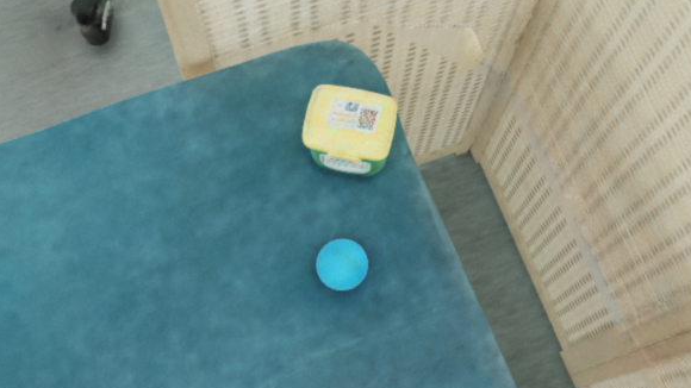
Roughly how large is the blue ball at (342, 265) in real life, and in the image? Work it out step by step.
Actual size ≈ 5.0 cm
Edges: (342, 239), (342, 290)
Apparent size = 290 − 239 = 51 px
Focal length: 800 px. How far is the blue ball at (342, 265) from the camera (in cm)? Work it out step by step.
Distance = focal length × actual size / apparent size = 800 × 5.0 / 51 = 78.4 cm
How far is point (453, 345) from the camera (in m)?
0.807
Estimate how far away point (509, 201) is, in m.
1.559
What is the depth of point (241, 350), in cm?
78.2
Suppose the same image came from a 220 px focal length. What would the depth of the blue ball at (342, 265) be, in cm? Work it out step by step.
Distance = focal length × actual size / apparent size = 220 × 5.0 / 51 = 21.6 cm
